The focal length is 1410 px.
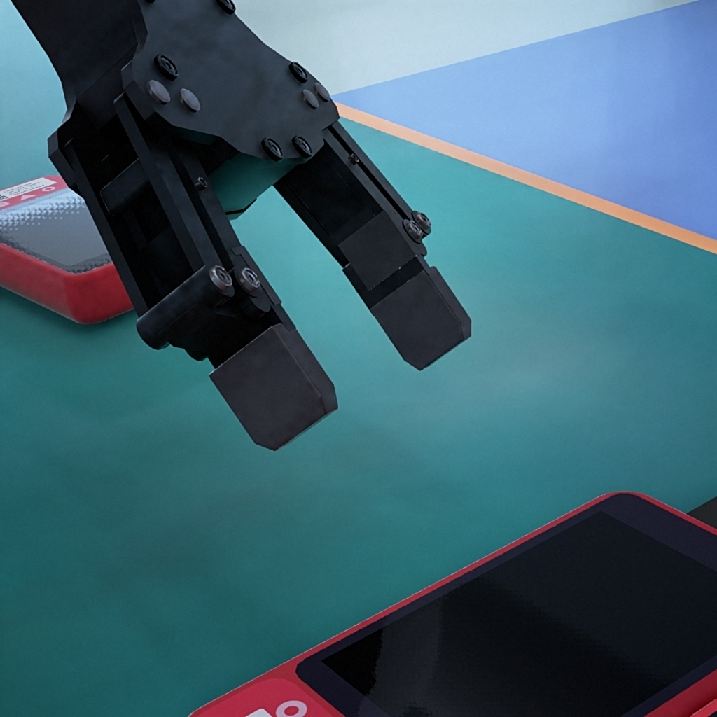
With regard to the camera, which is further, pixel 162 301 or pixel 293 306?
pixel 293 306

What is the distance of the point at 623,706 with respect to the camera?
25.0 centimetres

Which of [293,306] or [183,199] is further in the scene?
[293,306]

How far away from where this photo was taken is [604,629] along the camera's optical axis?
10.65 inches

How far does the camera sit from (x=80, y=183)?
277mm

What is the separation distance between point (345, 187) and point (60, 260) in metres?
0.20

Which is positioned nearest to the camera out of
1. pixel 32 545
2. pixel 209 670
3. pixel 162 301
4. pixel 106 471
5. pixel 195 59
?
pixel 162 301

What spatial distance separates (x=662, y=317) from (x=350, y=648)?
225mm

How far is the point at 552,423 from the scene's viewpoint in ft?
1.33

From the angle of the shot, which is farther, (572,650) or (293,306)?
(293,306)

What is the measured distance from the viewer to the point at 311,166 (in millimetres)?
341

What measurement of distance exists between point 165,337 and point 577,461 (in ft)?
0.52

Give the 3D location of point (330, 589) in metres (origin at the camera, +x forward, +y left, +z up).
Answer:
(0.342, 0.007, -0.056)

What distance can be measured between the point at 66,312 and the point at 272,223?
113 millimetres

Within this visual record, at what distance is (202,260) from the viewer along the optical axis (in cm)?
26.1

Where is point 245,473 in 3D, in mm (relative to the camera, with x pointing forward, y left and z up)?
(398, 32, -33)

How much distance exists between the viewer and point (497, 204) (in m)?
0.57

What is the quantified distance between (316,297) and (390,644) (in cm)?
24.7

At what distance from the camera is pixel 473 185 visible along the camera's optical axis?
600 millimetres

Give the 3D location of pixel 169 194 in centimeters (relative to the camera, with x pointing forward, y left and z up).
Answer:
(26.5, 3.6, 3.1)

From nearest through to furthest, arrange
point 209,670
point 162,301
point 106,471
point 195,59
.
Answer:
point 162,301 → point 195,59 → point 209,670 → point 106,471

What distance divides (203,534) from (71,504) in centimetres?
4.5

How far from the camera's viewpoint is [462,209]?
1.887 ft
